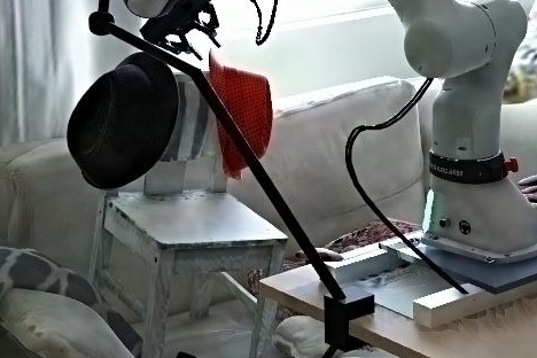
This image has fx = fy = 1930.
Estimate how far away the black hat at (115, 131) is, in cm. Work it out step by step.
Real span ~ 25.4 cm
Edges: (79, 168), (174, 74)
Apparent span = sqrt((174 - 79)**2 + (168 - 74)**2) = 134 px
Distance from the camera = focal length * real span / apparent span = 1930 * 25.4 / 134 = 365.8 cm
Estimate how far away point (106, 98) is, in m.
3.639
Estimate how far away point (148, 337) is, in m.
3.547
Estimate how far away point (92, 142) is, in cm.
364.8
